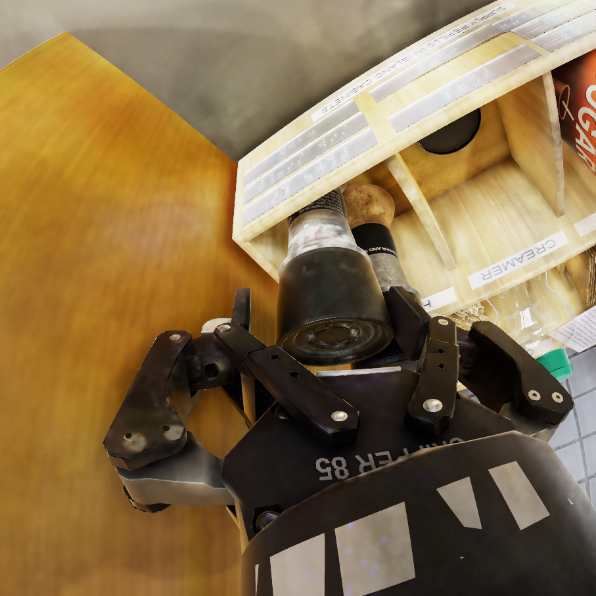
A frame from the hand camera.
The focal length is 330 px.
Measure the gap from the fingertips to point (102, 24). Report lengths in centimeters. Roughly is fine. Format: JSON -> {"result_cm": 22}
Self-check: in my camera frame, up or down to aim at point (324, 26)? Format: JSON -> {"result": "up"}
What lateral offset do the fingertips have to make up to be aligned with point (243, 203) in centimeters? Roughly is fine. Format: JSON Count right as positive. -> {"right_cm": -4}
Measure the sideways offset of point (324, 26) from the jaws. Report lengths in centimeters. Roughly is fine. Format: JSON Count right as positive. -> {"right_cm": 1}
